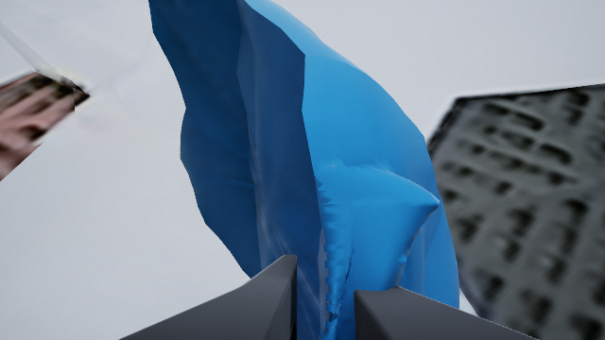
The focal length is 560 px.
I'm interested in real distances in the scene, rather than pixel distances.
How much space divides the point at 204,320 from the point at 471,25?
60.4 centimetres

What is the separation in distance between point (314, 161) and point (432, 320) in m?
0.031

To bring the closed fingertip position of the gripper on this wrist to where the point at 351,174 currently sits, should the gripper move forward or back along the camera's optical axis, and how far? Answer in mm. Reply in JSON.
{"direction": "back", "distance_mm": 34}

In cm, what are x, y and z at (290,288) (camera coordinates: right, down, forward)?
(-0.2, 1.8, 8.5)

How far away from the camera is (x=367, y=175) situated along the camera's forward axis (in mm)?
83

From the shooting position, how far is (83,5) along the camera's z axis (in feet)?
2.011

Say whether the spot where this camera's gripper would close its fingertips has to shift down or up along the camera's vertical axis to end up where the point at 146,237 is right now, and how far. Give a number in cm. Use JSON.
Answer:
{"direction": "down", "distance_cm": 2.6}

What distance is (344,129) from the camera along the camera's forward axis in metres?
0.087

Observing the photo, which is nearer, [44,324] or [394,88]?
[44,324]

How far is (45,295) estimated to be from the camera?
14.73 inches

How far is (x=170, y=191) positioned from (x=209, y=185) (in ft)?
0.751

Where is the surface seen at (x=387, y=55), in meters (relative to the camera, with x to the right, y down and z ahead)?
(0.086, -0.117, 0.568)

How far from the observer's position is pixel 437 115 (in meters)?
0.499

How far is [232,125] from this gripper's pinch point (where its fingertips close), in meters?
0.094

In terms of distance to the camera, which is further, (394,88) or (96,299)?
(394,88)

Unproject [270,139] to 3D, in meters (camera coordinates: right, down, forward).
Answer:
(-0.009, -0.008, 0.150)

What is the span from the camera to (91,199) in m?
0.437

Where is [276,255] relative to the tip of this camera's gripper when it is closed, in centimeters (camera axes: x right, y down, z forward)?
(-1.1, 0.4, 6.0)

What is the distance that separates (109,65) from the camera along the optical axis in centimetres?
53.9

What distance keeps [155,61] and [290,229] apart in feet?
1.528

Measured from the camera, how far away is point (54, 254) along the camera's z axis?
1.308 feet

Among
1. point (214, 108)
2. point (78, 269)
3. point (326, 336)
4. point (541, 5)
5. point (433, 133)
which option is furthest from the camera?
point (541, 5)

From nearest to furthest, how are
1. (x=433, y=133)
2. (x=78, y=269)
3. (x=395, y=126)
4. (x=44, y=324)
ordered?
(x=395, y=126) → (x=44, y=324) → (x=78, y=269) → (x=433, y=133)

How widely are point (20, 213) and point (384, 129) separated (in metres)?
0.409

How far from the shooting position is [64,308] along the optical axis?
366 mm

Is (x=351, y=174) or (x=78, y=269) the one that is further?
(x=78, y=269)

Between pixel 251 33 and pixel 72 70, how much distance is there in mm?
446
